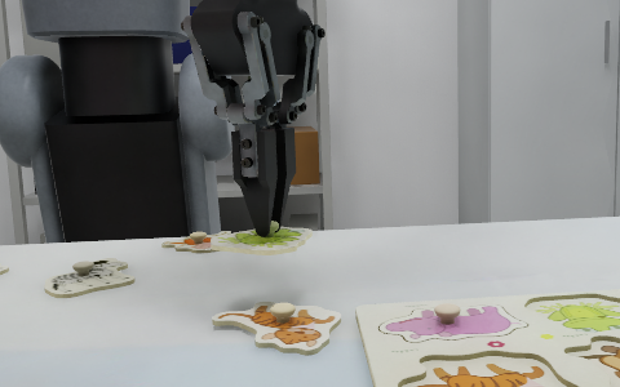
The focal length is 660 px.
### Tell me how far it is between the surface at (193, 121) and the surface at (310, 347). In meters, please. Format: JSON
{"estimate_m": 0.551}

### distance camera the surface at (193, 121)
In meters, please. Format: JSON
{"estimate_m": 0.819}

### In this picture, how far from the camera is the surface at (107, 129) in meters? Format: JSON
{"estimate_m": 0.822}

### Tell me how far into the scene the surface at (120, 209) sits, measured from the camera. In meters, please. Format: JSON
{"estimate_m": 0.859}

### Give the depth of the surface at (310, 347) relative to the camera. In meters, please. Format: JSON
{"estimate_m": 0.311}

### How far away does the surface at (193, 107) sit from the point where this was shot in meters? Format: JSON
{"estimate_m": 0.815}

### Who is nearer to the camera, the surface at (110, 18) or the surface at (474, 379)? Format: JSON
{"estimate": "surface at (474, 379)"}

### The surface at (120, 209) and the surface at (110, 18): distance in meters? Format: JSON
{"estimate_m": 0.236}

